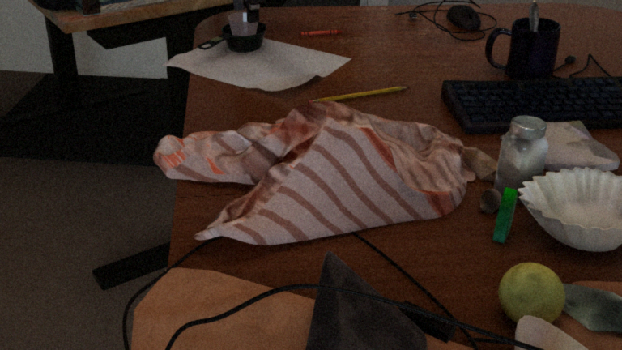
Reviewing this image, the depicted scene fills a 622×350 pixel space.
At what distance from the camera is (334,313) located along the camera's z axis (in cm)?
61.7

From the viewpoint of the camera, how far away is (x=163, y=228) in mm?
2189

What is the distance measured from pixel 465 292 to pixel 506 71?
61.9 centimetres

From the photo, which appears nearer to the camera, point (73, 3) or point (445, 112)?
point (445, 112)

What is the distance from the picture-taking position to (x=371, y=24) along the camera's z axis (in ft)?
4.863

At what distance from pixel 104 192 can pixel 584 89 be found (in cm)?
167.6

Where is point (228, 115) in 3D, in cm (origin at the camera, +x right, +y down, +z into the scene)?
(-13.0, -9.4, 110.6)

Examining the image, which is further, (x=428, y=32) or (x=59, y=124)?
(x=59, y=124)

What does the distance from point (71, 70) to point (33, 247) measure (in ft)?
3.015

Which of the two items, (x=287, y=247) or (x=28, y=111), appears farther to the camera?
(x=28, y=111)

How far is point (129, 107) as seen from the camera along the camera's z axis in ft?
9.392

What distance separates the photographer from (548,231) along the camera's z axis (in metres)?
0.831

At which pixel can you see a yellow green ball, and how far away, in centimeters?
[542,296], 67.6 centimeters

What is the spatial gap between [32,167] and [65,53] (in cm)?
49.8

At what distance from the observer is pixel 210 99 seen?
1.156m

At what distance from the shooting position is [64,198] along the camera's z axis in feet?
7.608

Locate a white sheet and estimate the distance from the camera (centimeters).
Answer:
[285, 59], 130.3 centimeters

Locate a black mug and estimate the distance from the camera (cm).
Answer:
[533,53], 119.7 cm

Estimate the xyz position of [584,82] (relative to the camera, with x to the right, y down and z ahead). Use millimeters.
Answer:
(458, -155, 1170)

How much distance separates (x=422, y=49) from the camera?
136.6cm

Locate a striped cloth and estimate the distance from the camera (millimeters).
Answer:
[373, 173], 857 millimeters
